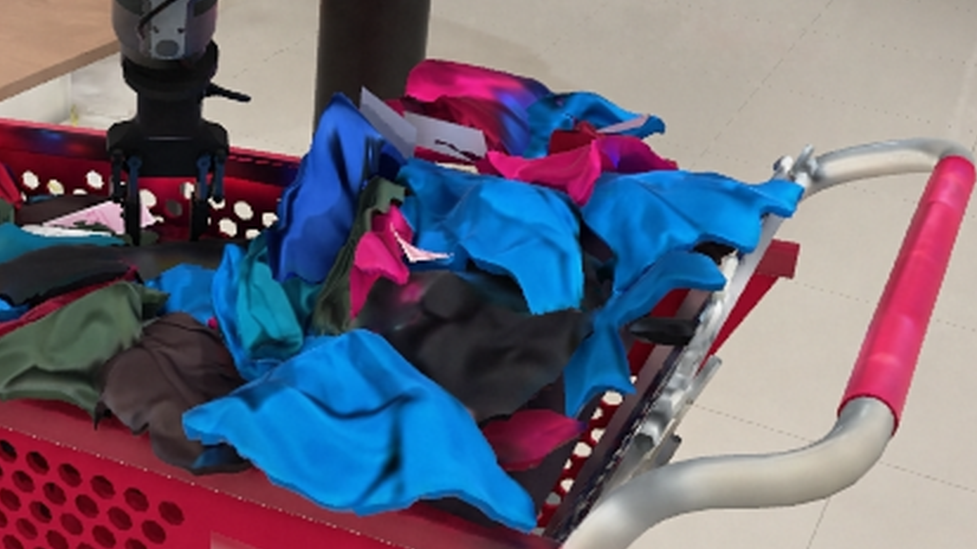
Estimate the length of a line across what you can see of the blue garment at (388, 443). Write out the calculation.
Actual size ≈ 18.4 cm
Opposite edges: (264, 376), (536, 524)
Apparent size = √((536 − 264)² + (524 − 376)²) = 310 px
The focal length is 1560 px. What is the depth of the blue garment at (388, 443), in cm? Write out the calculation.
Distance from the camera = focal length × actual size ÷ apparent size = 1560 × 18.4 ÷ 310 = 92.6 cm
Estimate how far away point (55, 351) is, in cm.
104.0
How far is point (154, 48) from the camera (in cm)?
106.8
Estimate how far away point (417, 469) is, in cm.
87.2
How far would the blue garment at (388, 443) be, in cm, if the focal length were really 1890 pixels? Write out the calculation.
Distance from the camera = focal length × actual size ÷ apparent size = 1890 × 18.4 ÷ 310 = 112.2 cm
